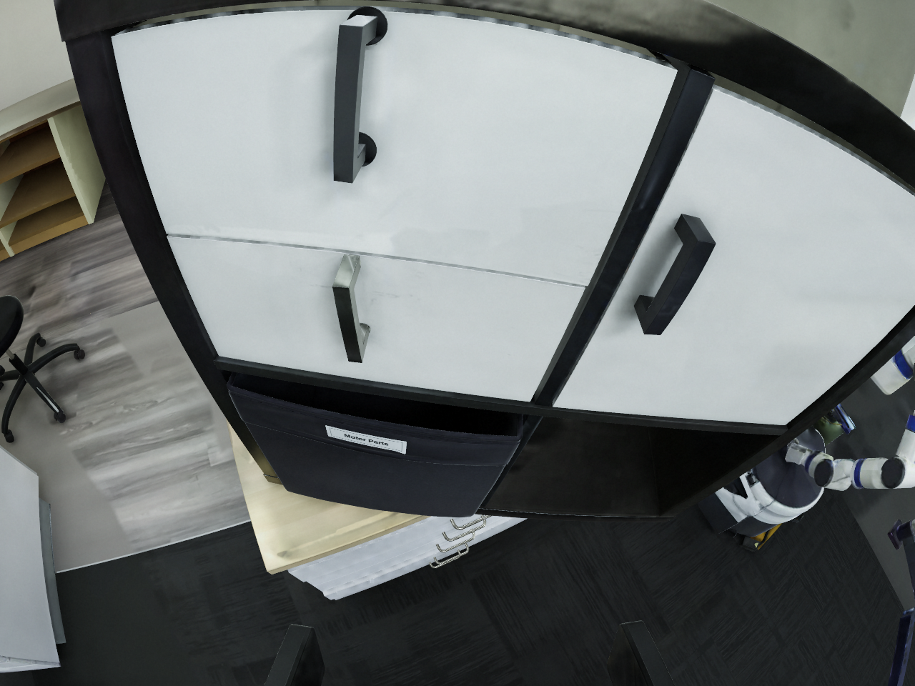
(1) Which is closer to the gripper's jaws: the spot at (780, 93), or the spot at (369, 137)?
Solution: spot at (369, 137)
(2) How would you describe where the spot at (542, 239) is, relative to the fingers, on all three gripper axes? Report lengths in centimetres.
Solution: 5.2 to the right, then 12.4 up, then 18.4 forward
